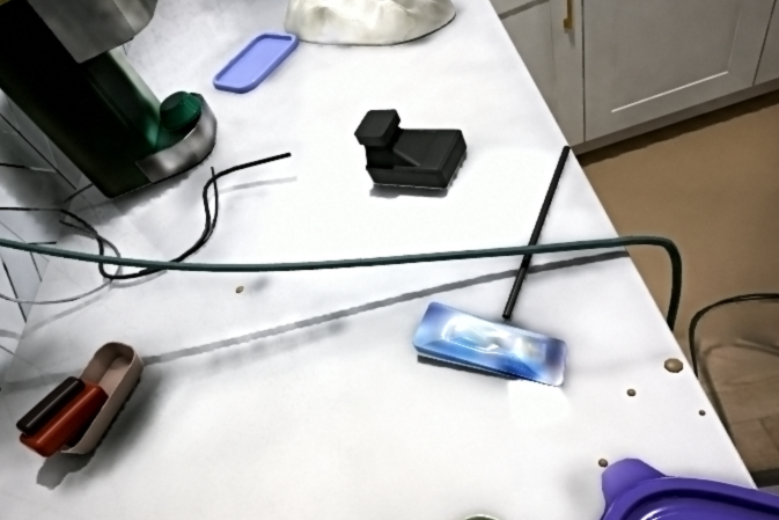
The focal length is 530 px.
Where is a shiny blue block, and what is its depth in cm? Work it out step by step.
Location: (499, 342)
Endpoints: (419, 326), (566, 361)
Apparent span = √((566 − 419)² + (361 − 326)²) = 151 px
True span ≈ 11.4 cm
Distance = focal length × true span / apparent span = 530 × 11.4 / 151 = 40.0 cm
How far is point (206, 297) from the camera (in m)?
0.569
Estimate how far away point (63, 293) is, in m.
0.670
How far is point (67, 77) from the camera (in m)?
0.615
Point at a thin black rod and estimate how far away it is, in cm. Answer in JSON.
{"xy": [537, 232], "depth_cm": 45.5}
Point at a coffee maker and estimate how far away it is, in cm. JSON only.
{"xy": [73, 92], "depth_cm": 62.9}
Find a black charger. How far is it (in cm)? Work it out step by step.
Location: (397, 158)
Endpoints: (363, 145), (465, 152)
Apparent span = √((465 − 363)² + (152 − 145)²) = 102 px
True span ≈ 10.6 cm
Distance = focal length × true span / apparent span = 530 × 10.6 / 102 = 55.1 cm
